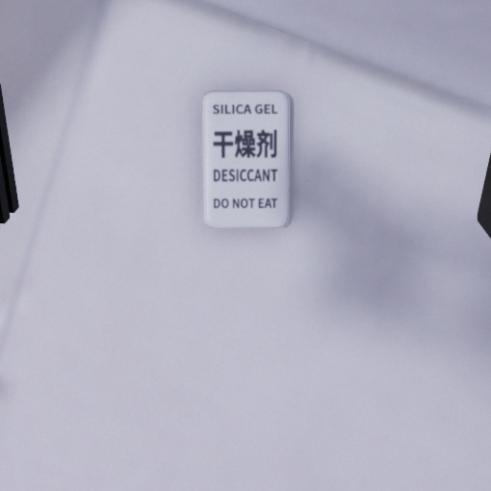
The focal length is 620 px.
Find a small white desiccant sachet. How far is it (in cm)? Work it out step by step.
Pixel: (252, 120)
Endpoints: (245, 89), (245, 228)
Size in pixels = 228 - 89 = 139 px
Real size ~ 4.4 cm
Depth = focal length * real size / size in pixels = 620 * 4.4 / 139 = 19.6 cm
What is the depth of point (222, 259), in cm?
20.9
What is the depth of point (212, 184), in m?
0.202
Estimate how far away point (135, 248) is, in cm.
20.9
